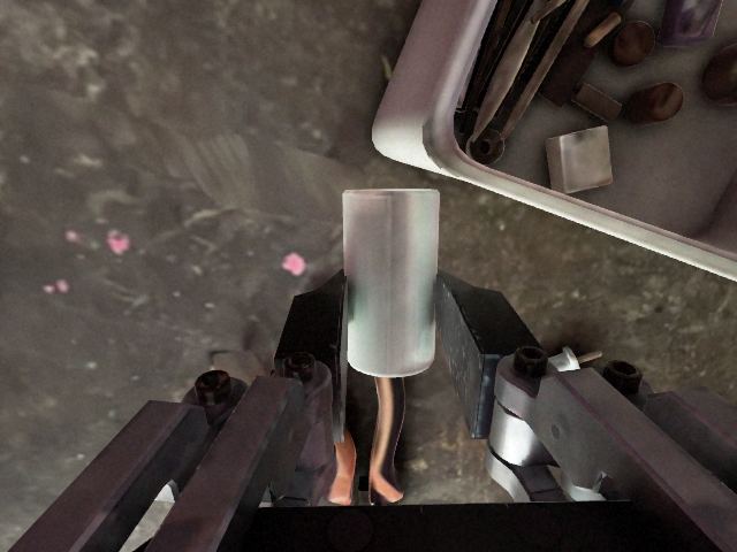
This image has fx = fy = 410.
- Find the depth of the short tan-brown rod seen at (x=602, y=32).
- Relative to the camera, the short tan-brown rod seen at (x=602, y=32) sits at a depth of 0.208 metres.
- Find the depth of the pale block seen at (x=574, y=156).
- Relative to the camera, the pale block seen at (x=574, y=156) sits at a depth of 0.213 metres.
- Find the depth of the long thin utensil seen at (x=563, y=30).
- Relative to the camera, the long thin utensil seen at (x=563, y=30) sits at a depth of 0.204 metres.
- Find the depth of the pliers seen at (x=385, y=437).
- Relative to the camera, the pliers seen at (x=385, y=437) sits at a depth of 0.262 metres.
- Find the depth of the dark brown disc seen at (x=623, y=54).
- Relative to the camera, the dark brown disc seen at (x=623, y=54) sits at a depth of 0.211 metres.
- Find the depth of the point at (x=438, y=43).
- Relative to the camera, the point at (x=438, y=43) sits at a depth of 0.178 metres.
